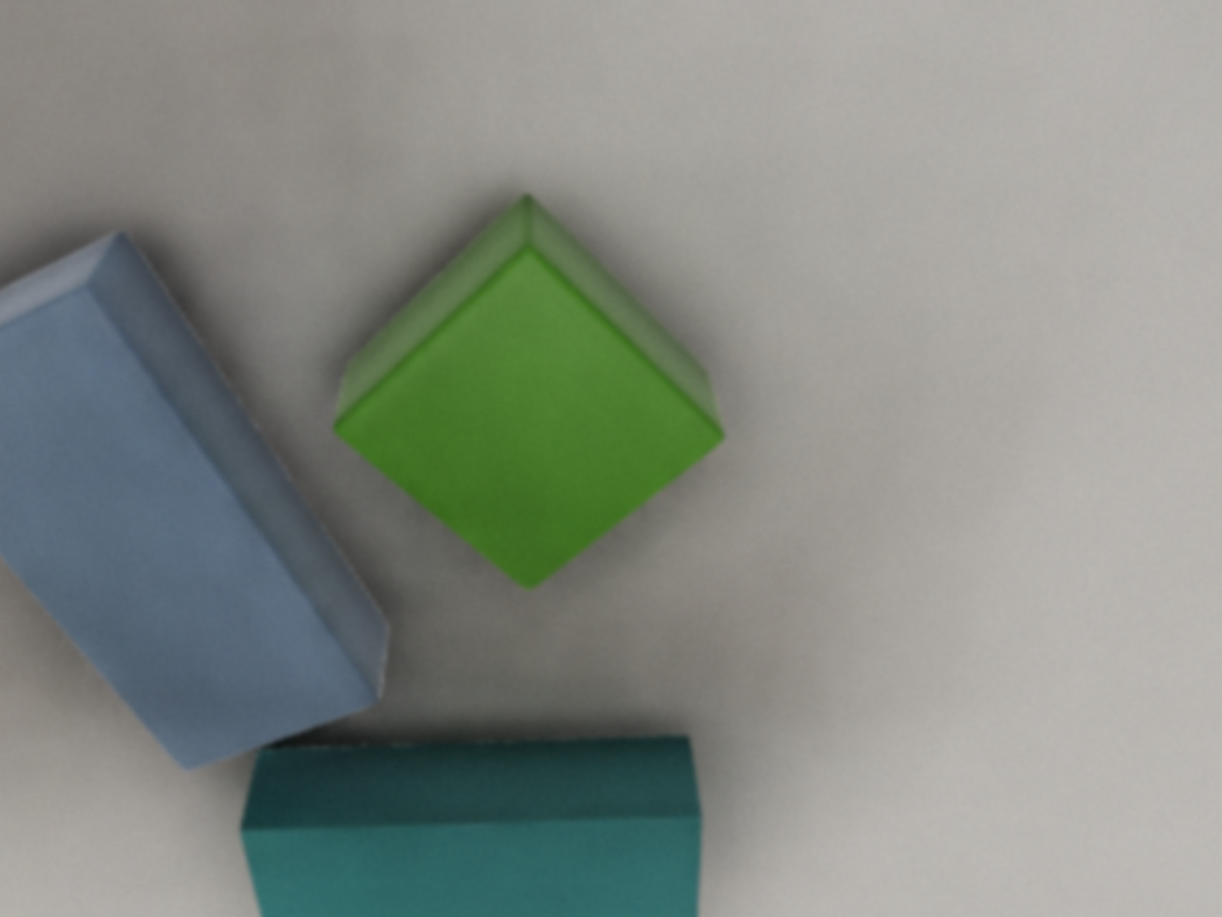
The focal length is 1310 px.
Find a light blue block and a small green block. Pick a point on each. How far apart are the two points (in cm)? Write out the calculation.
Light blue block: pixel (49, 371), depth ≈ 12.7 cm
Small green block: pixel (497, 441), depth ≈ 13.0 cm
Gap across the image ≈ 4.4 cm
Depth gap = 13.0 − 12.7 = 0.3 cm
Total distance = √(gap across the image² + depth gap²) = √(4.4² + 0.3²) = 4.4 cm
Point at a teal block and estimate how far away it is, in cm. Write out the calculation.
Pixel: (587, 881)
Edge pixels: (247, 861), (700, 846)
Apparent size = √((700 − 247)² + (861 − 846)²) = 453 px
True size ≈ 5.8 cm
Distance from the camera = focal length × true size / apparent size = 1310 × 5.8 / 453 = 16.8 cm
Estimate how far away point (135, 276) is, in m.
0.132
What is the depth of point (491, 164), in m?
0.129
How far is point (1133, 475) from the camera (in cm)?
14.8
